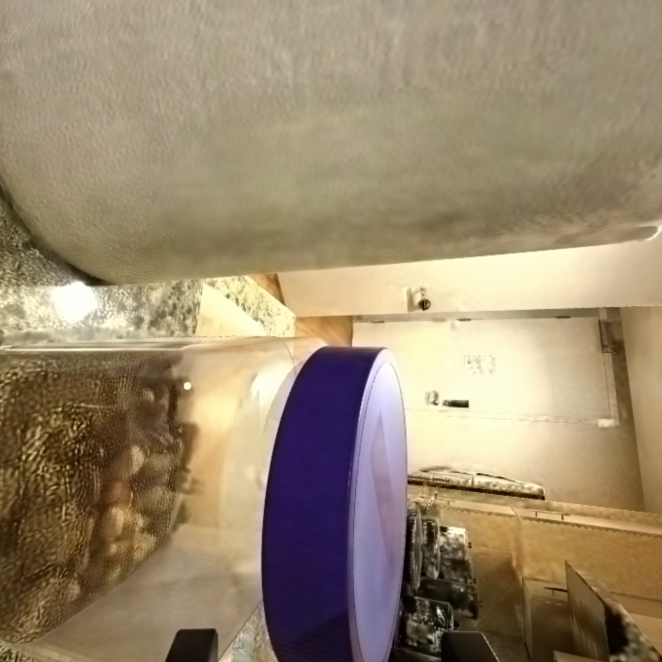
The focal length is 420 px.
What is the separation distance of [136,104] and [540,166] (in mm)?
144

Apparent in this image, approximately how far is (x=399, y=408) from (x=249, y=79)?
14.3 cm

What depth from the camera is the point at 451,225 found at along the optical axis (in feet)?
0.487

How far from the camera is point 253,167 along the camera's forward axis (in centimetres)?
15.2

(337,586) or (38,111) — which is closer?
(337,586)

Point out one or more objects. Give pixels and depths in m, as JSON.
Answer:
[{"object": "white paper towel roll", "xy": [306, 84], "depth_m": 0.136}]

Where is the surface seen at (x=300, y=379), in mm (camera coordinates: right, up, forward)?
(-10, -16, 133)

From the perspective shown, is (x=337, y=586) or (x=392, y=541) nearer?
(x=337, y=586)

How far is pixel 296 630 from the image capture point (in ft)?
0.358

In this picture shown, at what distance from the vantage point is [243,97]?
0.142 meters

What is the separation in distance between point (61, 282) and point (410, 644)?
1916mm

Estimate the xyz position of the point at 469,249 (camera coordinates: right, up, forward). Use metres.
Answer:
(0.058, 0.035, 0.180)

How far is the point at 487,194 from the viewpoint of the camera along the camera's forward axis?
13.6 cm

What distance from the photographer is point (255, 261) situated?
0.197 meters

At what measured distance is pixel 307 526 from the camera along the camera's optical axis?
0.107 meters

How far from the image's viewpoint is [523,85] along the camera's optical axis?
0.122 meters

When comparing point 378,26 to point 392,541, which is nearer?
point 378,26

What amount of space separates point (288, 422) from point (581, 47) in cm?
13.1
